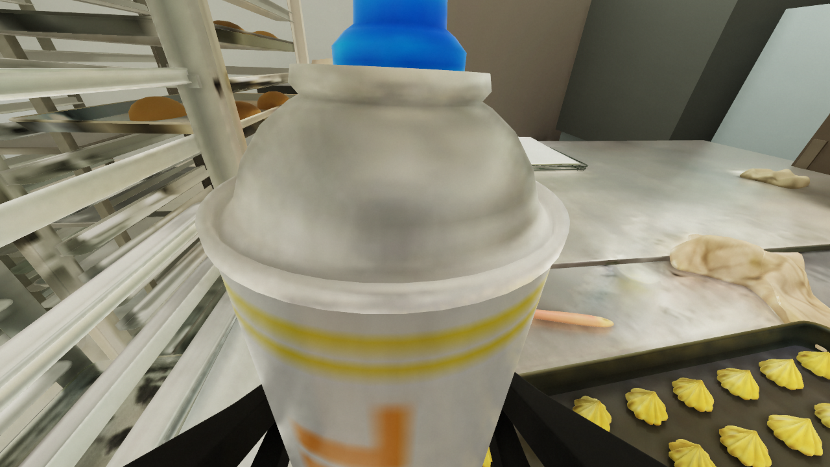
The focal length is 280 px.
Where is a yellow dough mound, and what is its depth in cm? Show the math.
Location: (757, 453)
Opposite edges: (732, 455), (759, 438)
Size in pixels = sqrt((759 - 732)^2 + (455 - 438)^2) = 32 px
Actual size: about 2.8 cm
Depth = focal length * actual size / size in pixels = 280 * 2.8 / 32 = 24.5 cm
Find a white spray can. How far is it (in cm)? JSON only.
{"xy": [374, 298], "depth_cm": 2.9}
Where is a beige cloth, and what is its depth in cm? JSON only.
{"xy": [753, 270], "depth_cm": 48.2}
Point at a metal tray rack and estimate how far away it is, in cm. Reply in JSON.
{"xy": [192, 78], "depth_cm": 34.4}
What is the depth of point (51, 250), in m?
0.58
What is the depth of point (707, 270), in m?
0.51
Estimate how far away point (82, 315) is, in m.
0.21
